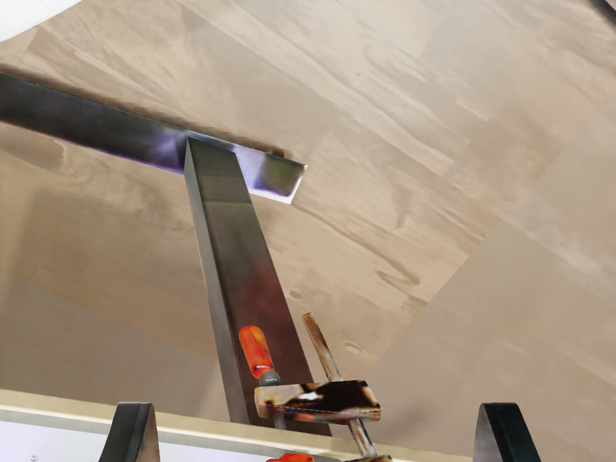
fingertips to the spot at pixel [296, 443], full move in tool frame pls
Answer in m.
left 0.011, down 0.280 and forward 0.320

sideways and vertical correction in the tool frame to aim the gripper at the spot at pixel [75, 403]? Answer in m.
left 0.164 and down 0.220

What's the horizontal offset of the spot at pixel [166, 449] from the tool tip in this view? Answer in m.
left 0.101

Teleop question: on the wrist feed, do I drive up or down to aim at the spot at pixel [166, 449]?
down

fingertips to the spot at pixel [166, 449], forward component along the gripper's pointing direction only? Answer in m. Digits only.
0.281

